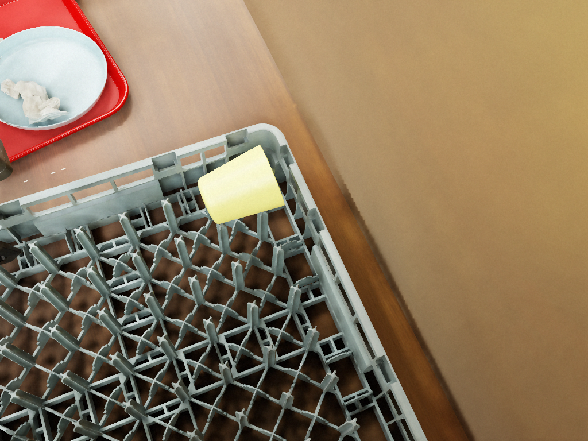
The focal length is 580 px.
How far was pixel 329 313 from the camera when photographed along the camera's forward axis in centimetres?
74.8

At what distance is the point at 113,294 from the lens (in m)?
0.72

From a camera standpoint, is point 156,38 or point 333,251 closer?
point 333,251

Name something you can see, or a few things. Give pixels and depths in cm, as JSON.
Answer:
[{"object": "yellow cup", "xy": [257, 194], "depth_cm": 65.0}, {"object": "white crumpled tissue", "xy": [33, 101], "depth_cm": 83.1}, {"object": "gray dishwasher rack", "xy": [53, 228], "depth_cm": 74.0}]

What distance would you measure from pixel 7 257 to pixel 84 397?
237 millimetres

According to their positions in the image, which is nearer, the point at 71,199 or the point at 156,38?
the point at 71,199

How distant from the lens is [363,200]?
75.3cm

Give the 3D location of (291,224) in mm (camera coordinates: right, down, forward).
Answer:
(-4, 6, 794)

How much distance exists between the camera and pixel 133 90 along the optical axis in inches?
34.56

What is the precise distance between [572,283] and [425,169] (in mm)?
190

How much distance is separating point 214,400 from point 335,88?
0.41 m

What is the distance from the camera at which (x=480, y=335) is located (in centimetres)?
56.9

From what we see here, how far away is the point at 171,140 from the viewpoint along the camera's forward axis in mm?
844

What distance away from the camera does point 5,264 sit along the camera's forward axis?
75.1cm

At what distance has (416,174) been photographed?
0.58m

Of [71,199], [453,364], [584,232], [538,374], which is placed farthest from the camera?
[71,199]

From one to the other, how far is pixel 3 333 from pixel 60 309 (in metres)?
0.08

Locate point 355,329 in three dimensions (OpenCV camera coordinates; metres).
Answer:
(0.072, 0.128, 0.677)
